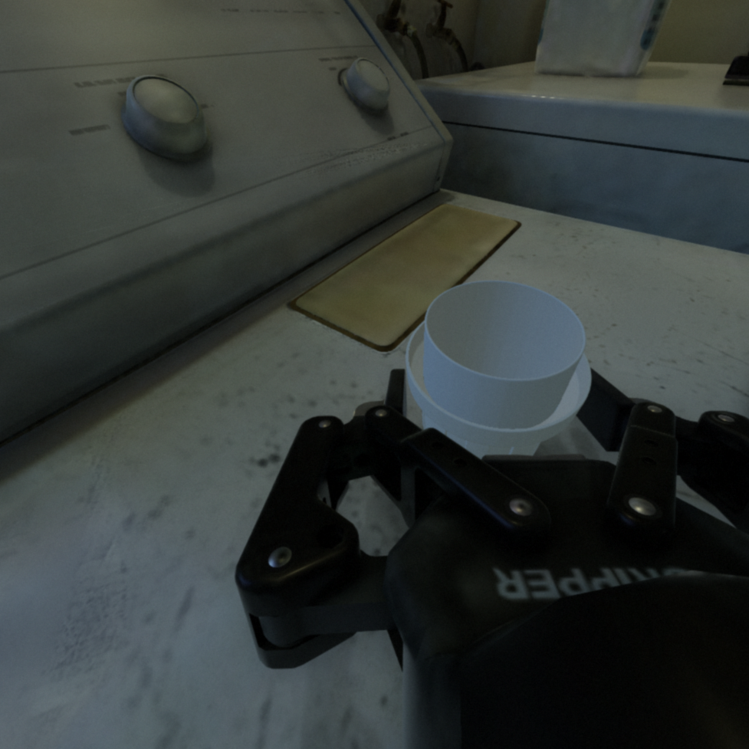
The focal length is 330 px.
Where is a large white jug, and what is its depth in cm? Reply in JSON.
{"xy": [586, 31], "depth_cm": 51.2}
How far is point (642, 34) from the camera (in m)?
0.492
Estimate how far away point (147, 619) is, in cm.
11.5
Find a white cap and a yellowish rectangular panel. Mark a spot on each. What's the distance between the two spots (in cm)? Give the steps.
White cap: at (494, 369), depth: about 17.7 cm
Yellowish rectangular panel: at (384, 285), depth: about 25.3 cm
Difference in the image plane: about 9.0 cm
Depth difference = 25.3 - 17.7 = 7.6 cm
Total distance = sqrt(difference in the image plane^2 + depth difference^2) = sqrt(9.0^2 + 7.6^2) = 11.8 cm
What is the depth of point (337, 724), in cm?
9.7
